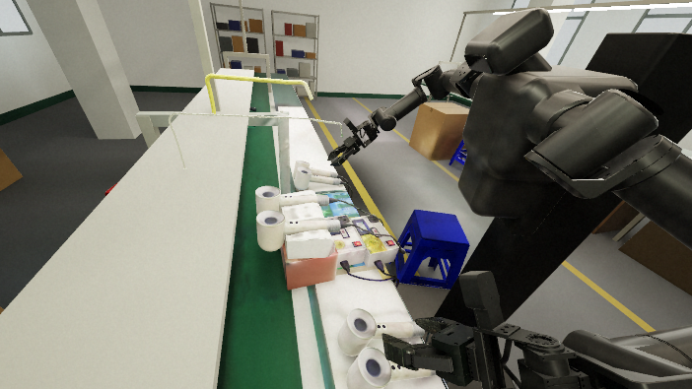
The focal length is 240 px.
Q: Could you check if the spot at pixel 220,201 is closer to the camera than 0.28 meters?
a) No
b) Yes
A: a
Q: Give me the range from the camera to the white hair dryer at pixel 271,238.
a) 0.236 meters
b) 0.389 meters
c) 0.641 meters
A: c
Q: Camera-to-spot at pixel 516,164 range?
a) 0.546 meters
b) 1.074 meters
A: a
Q: Can you tell how far the white block at pixel 299,243 is from the camera?
a) 0.661 meters
b) 0.381 meters
A: a
Q: In the actual world, the spot at pixel 220,201 is how far from the white block at pixel 299,243?
a) 2.929 meters
b) 0.290 meters
c) 0.627 meters
d) 1.356 meters
A: b
Q: Say the depth of the spot at pixel 195,221.
a) 0.369 meters
b) 1.157 meters
c) 0.654 meters
A: a
Q: Give me the depth of the spot at pixel 77,382.
a) 0.108 meters
b) 0.331 meters
c) 0.189 meters
d) 0.580 meters
A: c
Q: Under 0.4 meters from the camera, the spot at pixel 312,353?
a) No
b) Yes
A: a
